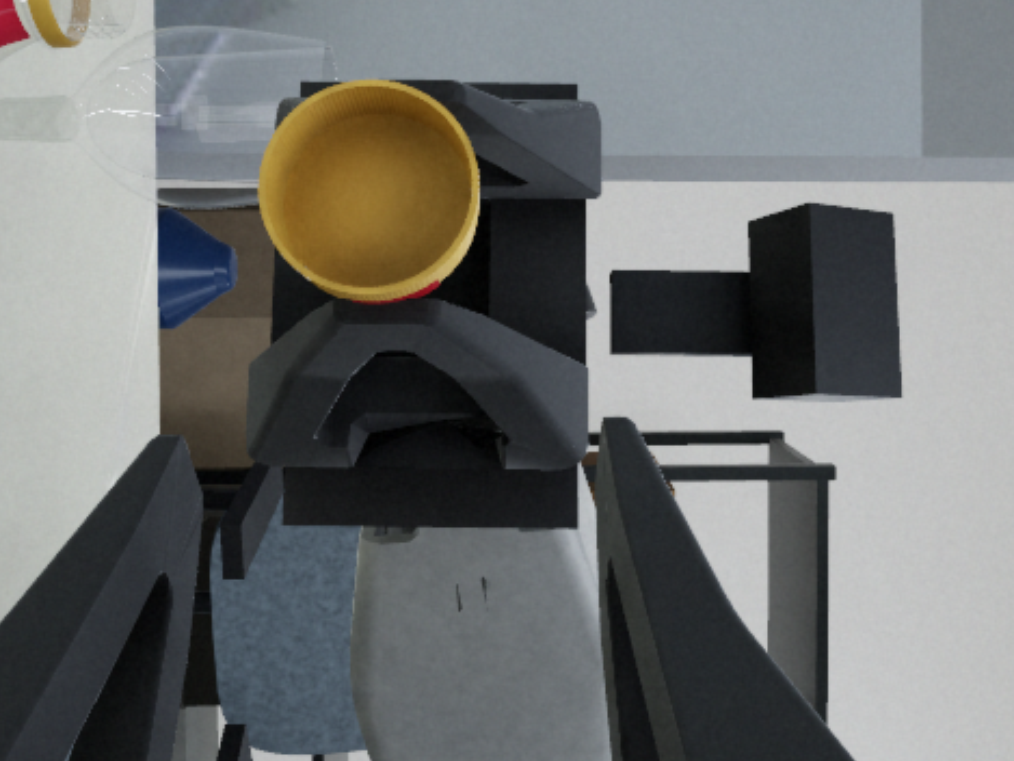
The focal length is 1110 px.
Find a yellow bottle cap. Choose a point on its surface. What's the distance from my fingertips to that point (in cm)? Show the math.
Where the fingertips would meet: pixel (394, 455), depth ~ 13.0 cm
Yellow bottle cap: pixel (390, 191), depth ~ 16.0 cm
Ahead = object depth - fingertip depth = 16.0 - 13.0 = 3.0 cm
Right of the fingertips ~ -0.3 cm
Down from the fingertips ~ -3.3 cm
Total distance = sqrt(ahead**2 + right**2 + down**2) = sqrt(3.0**2 + (-0.3)**2 + (-3.3)**2) = 4.5 cm
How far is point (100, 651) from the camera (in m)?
0.102
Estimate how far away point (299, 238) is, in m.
0.159
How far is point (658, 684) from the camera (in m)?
0.090
